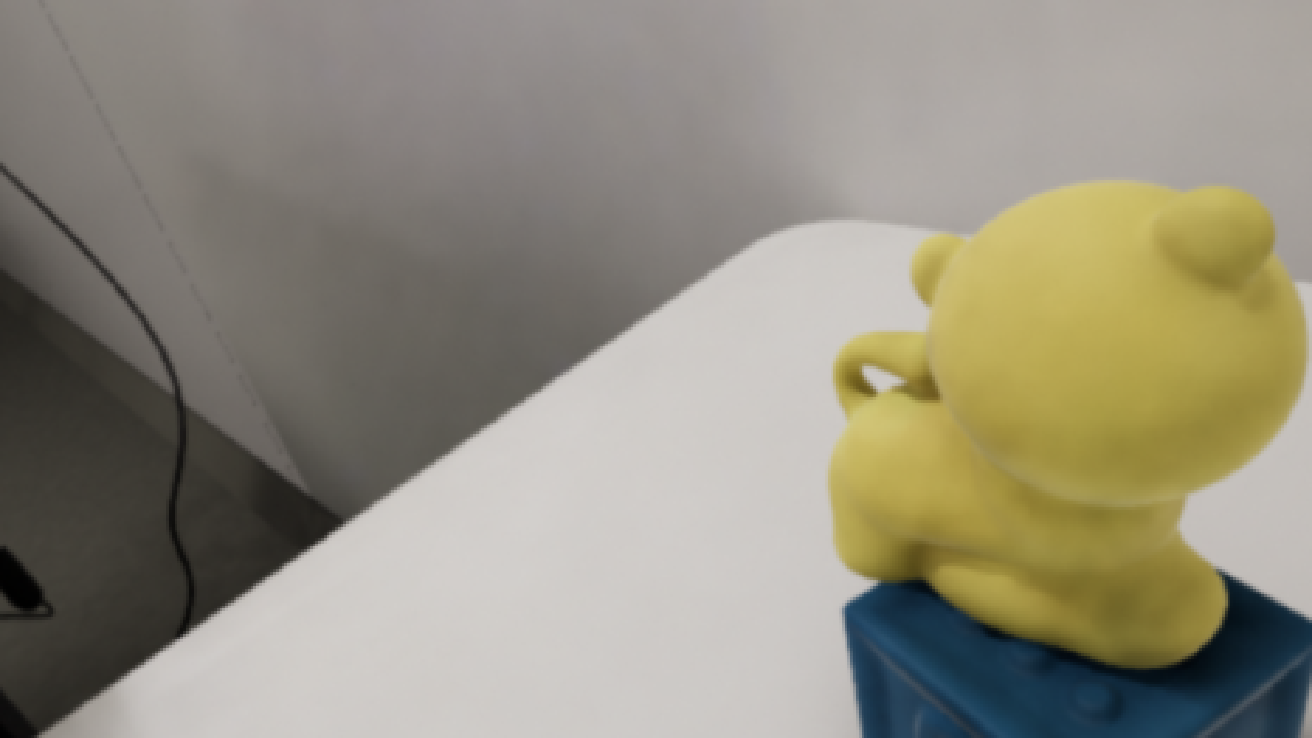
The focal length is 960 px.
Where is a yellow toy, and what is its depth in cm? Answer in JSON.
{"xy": [1105, 440], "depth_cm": 11.8}
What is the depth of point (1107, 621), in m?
0.152
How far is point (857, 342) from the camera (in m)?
0.172
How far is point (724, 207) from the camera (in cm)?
50.6
